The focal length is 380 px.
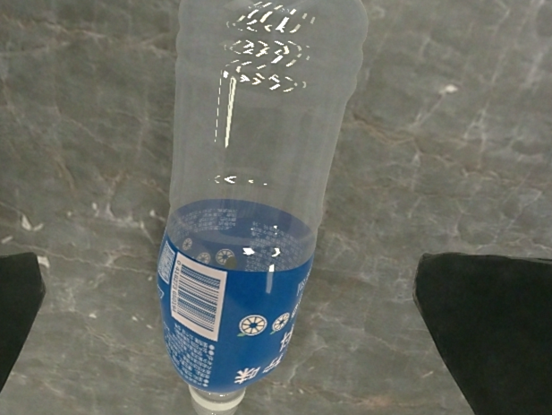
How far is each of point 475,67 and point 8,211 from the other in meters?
0.239

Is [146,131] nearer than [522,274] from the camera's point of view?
No

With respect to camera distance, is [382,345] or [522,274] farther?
[382,345]

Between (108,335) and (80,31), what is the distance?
0.179 m

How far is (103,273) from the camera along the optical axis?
212 mm

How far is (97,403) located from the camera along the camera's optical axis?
0.855ft

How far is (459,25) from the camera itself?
0.171 m

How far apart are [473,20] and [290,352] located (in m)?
0.198

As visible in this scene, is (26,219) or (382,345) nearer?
(26,219)

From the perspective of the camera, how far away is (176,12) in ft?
0.512

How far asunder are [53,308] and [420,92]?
23.4cm

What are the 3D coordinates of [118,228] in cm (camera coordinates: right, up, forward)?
(-8.7, -1.1, 20.0)

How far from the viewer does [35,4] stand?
0.486 ft

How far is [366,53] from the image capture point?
172 mm

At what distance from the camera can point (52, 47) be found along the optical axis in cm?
15.7

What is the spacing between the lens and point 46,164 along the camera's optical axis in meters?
0.180

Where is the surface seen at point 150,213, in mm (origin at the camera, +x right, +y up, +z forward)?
(-68, -3, 198)
